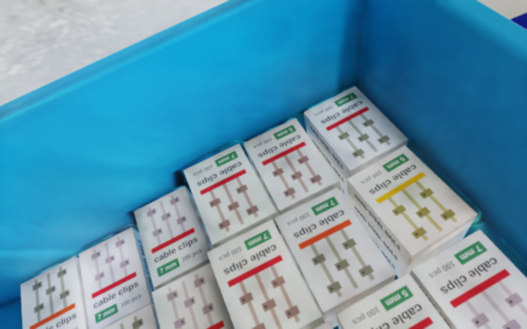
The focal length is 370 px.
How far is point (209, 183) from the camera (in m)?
0.387
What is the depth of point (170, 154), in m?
0.381
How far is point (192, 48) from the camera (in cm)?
30.4
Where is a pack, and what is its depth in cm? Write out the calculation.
Location: (428, 216)
Edge pixels: (377, 161), (444, 242)
Size in the image = √((444 - 377)² + (242 - 161)²) = 105 px
True size ≈ 9.2 cm
Distance = focal length × true size / size in the image = 370 × 9.2 / 105 = 32.4 cm
